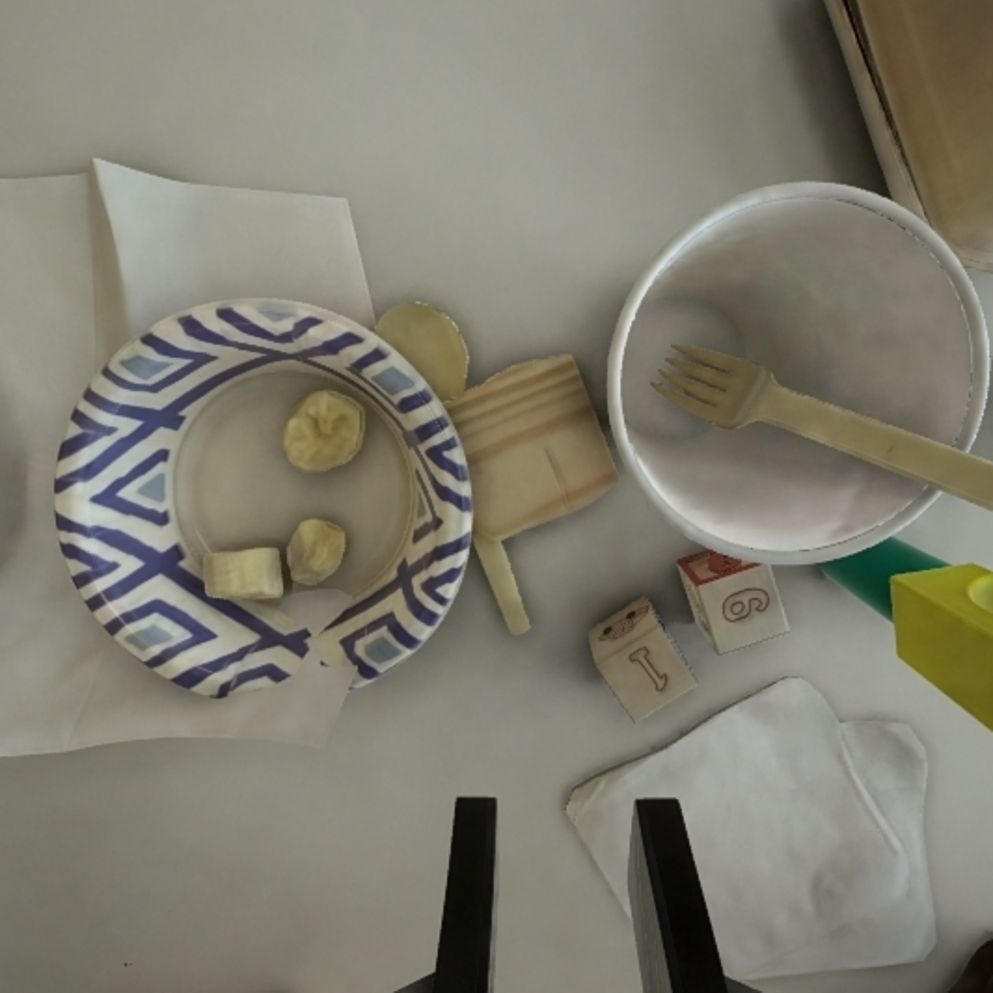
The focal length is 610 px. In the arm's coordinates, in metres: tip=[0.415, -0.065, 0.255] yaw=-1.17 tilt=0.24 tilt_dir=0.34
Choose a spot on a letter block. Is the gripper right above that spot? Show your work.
Letter block: at (636, 666)
Spot straight below the gripper: (536, 541)
Gap right in the image: about 0.038 m
Gap up in the image: about -0.040 m
Image right, in the arm's axes = (cos(yaw), sin(yaw)) = (cos(-1.17), sin(-1.17)) = (0.390, -0.921)
Image up, in the arm's axes = (-sin(yaw), cos(yaw)) = (0.921, 0.390)
Move = gap right * image right + gap up * image up = 0.038 * (0.390, -0.921) + (-0.040) * (0.921, 0.390) = (-0.022, -0.051) m
Target = tip + move = (0.415, -0.065) + (-0.022, -0.051) = (0.393, -0.116) m
Distance to move = sqrt((-0.022)^2 + (-0.051)^2) = 0.056 m
Lined up (within 0.02 m)? 0.056 >= 0.02, so no
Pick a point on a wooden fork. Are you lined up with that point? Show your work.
Wooden fork: at (755, 379)
Spot straight below the gripper: (536, 541)
Gap right in the image: about 0.072 m
Gap up in the image: about 0.072 m
Image right, in the arm's axes = (cos(yaw), sin(yaw)) = (cos(-1.17), sin(-1.17)) = (0.390, -0.921)
Image up, in the arm's axes = (-sin(yaw), cos(yaw)) = (0.921, 0.390)
Move = gap right * image right + gap up * image up = 0.072 * (0.390, -0.921) + 0.072 * (0.921, 0.390) = (0.094, -0.038) m
Target = tip + move = (0.415, -0.065) + (0.094, -0.038) = (0.509, -0.103) m
Distance to move = sqrt(0.094^2 + (-0.038)^2) = 0.101 m
Lined up (within 0.02 m)? 0.101 >= 0.02, so no
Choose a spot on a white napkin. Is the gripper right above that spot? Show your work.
White napkin: at (893, 783)
Spot straight below the gripper: (536, 541)
Gap right in the image: about 0.162 m
Gap up in the image: about -0.113 m
Image right, in the arm's axes = (cos(yaw), sin(yaw)) = (cos(-1.17), sin(-1.17)) = (0.390, -0.921)
Image up, in the arm's axes = (-sin(yaw), cos(yaw)) = (0.921, 0.390)
Move = gap right * image right + gap up * image up = 0.162 * (0.390, -0.921) + (-0.113) * (0.921, 0.390) = (-0.041, -0.193) m
Target = tip + move = (0.415, -0.065) + (-0.041, -0.193) = (0.374, -0.258) m
Distance to move = sqrt((-0.041)^2 + (-0.193)^2) = 0.197 m
Lined up (within 0.02 m)? 0.197 >= 0.02, so no
